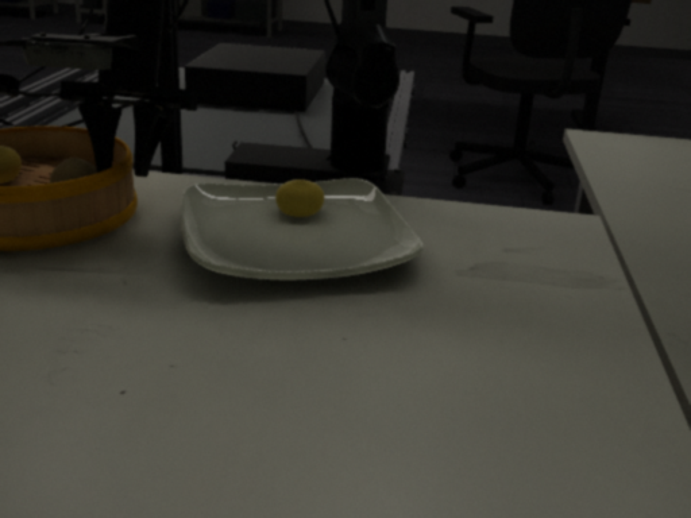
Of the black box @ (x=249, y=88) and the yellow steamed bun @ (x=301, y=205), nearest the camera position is the yellow steamed bun.
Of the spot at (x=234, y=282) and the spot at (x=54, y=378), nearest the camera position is the spot at (x=54, y=378).
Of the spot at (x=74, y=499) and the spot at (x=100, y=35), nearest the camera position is the spot at (x=74, y=499).
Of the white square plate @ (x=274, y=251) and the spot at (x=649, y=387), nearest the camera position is the spot at (x=649, y=387).
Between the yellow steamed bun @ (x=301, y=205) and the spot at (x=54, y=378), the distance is 35.2 cm.
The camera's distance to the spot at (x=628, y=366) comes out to 63.5 cm.
